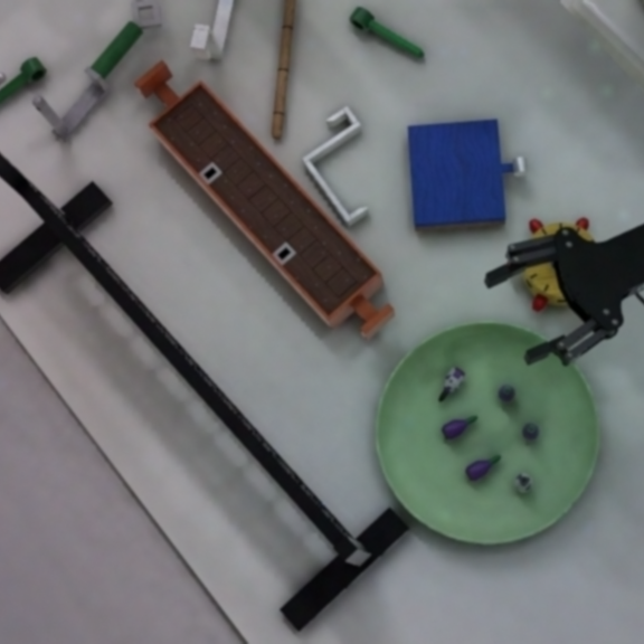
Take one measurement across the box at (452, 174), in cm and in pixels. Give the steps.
Actual size ≈ 10.6 cm
Endpoints: (411, 178), (527, 169)
Apparent size = √((527 − 411)² + (178 − 169)²) = 116 px
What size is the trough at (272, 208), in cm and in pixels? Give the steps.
Actual size ≈ 32.9 cm
Endpoints: (146, 71), (381, 327)
Apparent size = √((381 − 146)² + (327 − 71)²) = 348 px
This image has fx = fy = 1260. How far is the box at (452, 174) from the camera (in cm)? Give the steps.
Distance = focal length × actual size / apparent size = 1260 × 10.6 / 116 = 115.1 cm
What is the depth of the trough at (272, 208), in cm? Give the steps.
Distance = focal length × actual size / apparent size = 1260 × 32.9 / 348 = 119.1 cm
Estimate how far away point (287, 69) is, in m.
1.206
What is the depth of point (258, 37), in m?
1.223
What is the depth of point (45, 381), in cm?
116.0
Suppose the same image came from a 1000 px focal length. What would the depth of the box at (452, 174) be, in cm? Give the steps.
Distance = focal length × actual size / apparent size = 1000 × 10.6 / 116 = 91.4 cm
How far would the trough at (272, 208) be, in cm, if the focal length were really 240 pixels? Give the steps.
Distance = focal length × actual size / apparent size = 240 × 32.9 / 348 = 22.7 cm
